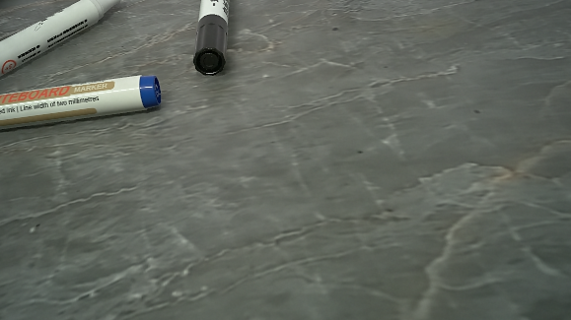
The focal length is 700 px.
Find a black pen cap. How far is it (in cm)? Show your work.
Position in the image: (213, 47)
Edges: (195, 43), (226, 46)
Size in pixels = sqrt((226 - 195)**2 + (46 - 43)**2) = 31 px
True size ~ 1.3 cm
Depth = focal length * true size / size in pixels = 700 * 1.3 / 31 = 29.4 cm
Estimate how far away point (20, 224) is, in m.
0.227
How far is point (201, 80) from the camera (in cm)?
29.3
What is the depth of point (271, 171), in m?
0.231
